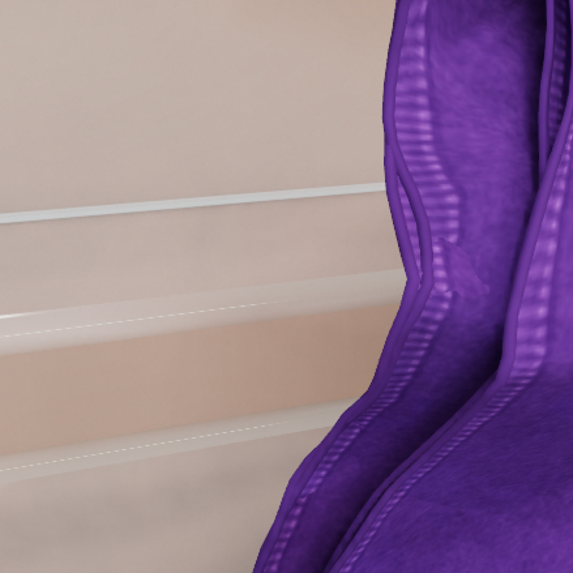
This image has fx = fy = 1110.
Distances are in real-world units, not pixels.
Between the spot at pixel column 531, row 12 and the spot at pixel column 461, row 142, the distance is 3.2 centimeters.
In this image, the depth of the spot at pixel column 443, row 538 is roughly 21.6 centimeters.
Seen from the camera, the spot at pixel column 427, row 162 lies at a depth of 17.4 centimeters.
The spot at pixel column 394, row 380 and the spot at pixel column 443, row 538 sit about 5.7 centimeters from each other.
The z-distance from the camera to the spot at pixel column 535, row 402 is 17.4 centimeters.
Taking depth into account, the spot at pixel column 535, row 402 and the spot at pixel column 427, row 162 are 4.1 centimeters apart.
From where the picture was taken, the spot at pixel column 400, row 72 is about 17.4 centimeters away.
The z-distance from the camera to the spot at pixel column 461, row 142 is 17.6 centimeters.
